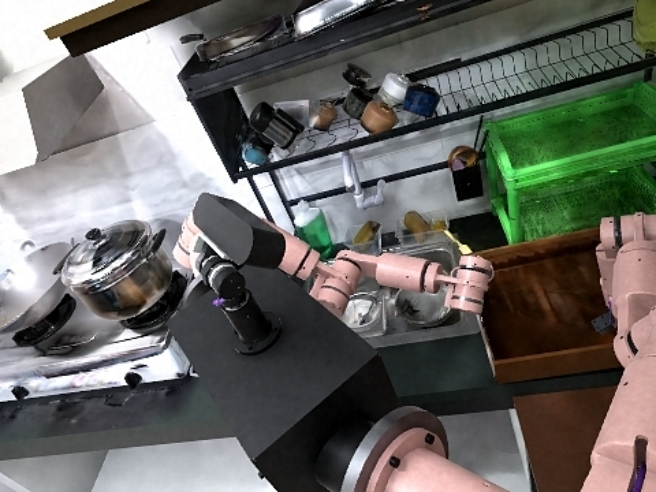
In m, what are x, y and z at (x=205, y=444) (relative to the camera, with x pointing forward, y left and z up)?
(2.022, 0.532, -0.864)

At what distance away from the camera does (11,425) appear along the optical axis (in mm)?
1473

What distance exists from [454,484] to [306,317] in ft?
0.835

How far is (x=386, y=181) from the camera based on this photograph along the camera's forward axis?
146.5 cm

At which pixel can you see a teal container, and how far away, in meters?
(254,151), 1.131 meters

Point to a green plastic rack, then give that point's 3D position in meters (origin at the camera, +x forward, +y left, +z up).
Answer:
(603, 141), at (1.166, -0.667, 0.254)

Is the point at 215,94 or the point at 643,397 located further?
the point at 215,94

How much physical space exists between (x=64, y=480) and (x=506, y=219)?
1.982m

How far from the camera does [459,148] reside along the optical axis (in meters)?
1.314

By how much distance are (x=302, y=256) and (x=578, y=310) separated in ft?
2.146

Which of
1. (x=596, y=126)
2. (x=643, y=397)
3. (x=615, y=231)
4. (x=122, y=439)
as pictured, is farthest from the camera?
(x=122, y=439)

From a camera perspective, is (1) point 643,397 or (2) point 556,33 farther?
(2) point 556,33

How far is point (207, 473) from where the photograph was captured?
191.5 centimetres

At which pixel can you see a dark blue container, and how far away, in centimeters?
(425, 97), 104.1 centimeters

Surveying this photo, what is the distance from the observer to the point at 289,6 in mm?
1169

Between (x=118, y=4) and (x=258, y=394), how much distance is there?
650 millimetres

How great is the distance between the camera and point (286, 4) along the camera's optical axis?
1.167 metres

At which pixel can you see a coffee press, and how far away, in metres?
(287, 133), 1.127 metres

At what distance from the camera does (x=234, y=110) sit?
127.4 cm

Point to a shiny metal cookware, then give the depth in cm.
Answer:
[88,257], 126.1 cm

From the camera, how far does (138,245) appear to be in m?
1.268

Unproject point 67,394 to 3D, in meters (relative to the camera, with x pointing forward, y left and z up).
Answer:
(1.502, 0.849, -0.484)
